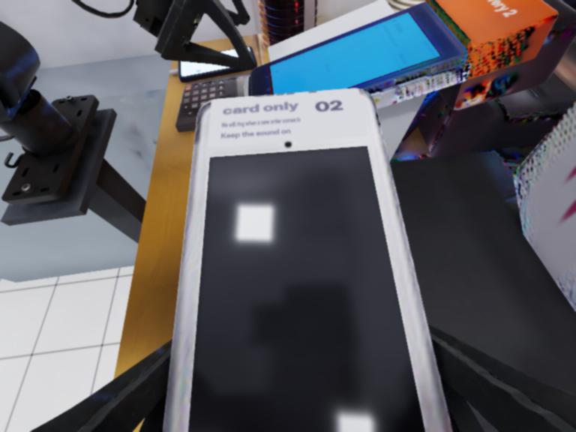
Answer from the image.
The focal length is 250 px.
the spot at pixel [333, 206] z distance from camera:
3.5 in.
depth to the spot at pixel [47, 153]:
13.3 in.
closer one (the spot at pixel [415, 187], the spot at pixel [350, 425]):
The spot at pixel [350, 425].
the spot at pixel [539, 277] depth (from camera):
6.9 in.
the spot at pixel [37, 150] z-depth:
13.0 in.
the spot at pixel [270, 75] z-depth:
8.6 in.
